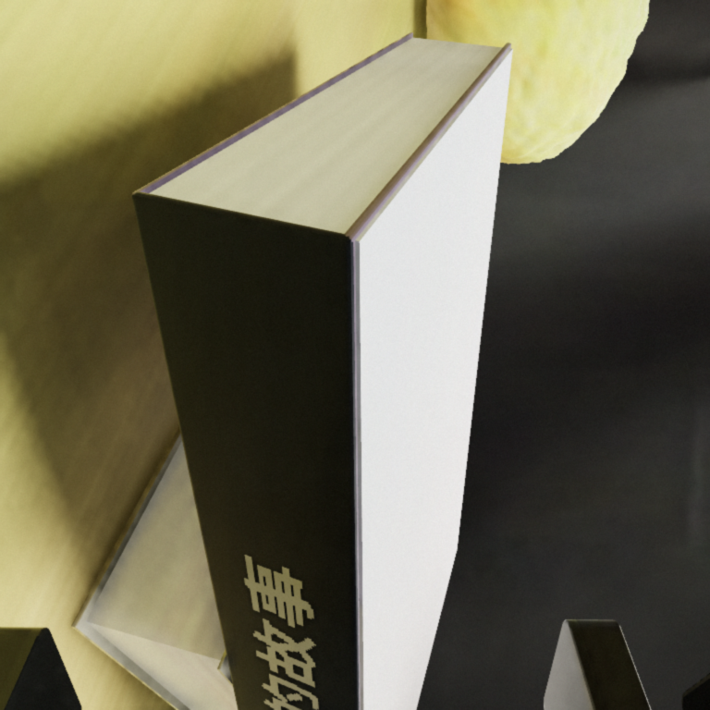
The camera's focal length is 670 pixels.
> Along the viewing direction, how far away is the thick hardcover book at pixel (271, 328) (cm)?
The z-distance from the camera to the thick hardcover book at pixel (271, 328) is 9.6 cm.
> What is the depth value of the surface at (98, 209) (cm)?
From the viewpoint of this photo, the surface at (98, 209) is 14.8 cm away.
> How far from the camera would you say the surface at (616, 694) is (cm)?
The surface at (616, 694) has a depth from the camera of 7.8 cm.
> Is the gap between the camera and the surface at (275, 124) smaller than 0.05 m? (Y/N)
N.
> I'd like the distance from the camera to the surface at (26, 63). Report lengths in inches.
From the lens, the surface at (26, 63) is about 4.8 in away.
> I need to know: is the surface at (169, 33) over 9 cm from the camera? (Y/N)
Y.
